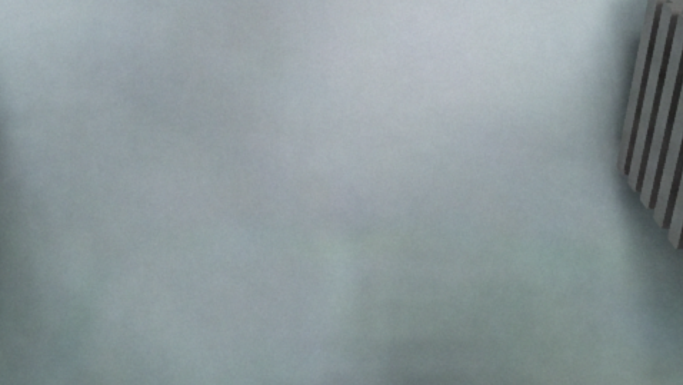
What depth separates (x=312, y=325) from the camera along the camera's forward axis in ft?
0.34

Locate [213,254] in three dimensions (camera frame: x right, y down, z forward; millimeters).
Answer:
(-16, 8, 103)

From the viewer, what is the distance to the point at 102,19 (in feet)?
0.33

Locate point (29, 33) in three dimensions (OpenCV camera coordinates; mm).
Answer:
(-38, -19, 100)

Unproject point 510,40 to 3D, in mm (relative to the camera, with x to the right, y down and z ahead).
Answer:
(21, -19, 102)

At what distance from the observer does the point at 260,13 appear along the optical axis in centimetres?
10.0

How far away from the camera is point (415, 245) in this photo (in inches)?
4.08

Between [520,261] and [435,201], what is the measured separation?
0.01 metres

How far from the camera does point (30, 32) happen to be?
10.0 cm

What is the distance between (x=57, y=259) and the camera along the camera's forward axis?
0.336ft

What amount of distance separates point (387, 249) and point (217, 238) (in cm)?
2.1

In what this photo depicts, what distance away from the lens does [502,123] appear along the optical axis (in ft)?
0.34

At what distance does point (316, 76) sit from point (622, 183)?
4.1cm

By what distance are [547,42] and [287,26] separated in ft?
0.11

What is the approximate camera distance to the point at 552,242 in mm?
104

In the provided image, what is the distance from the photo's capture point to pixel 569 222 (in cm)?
10.4
